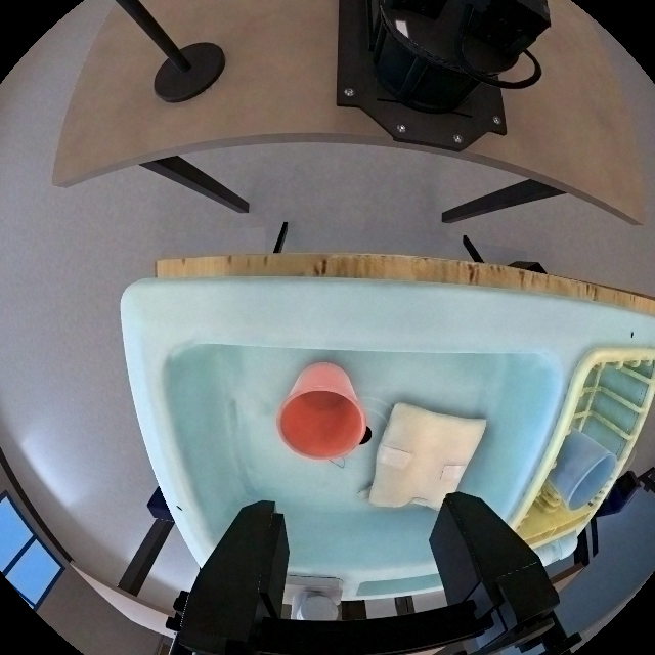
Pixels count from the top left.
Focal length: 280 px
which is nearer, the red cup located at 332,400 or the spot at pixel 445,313 The spot at pixel 445,313
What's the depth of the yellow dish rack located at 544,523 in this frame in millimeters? ~145 mm
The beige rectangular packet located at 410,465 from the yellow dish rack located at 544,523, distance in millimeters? ~149 mm
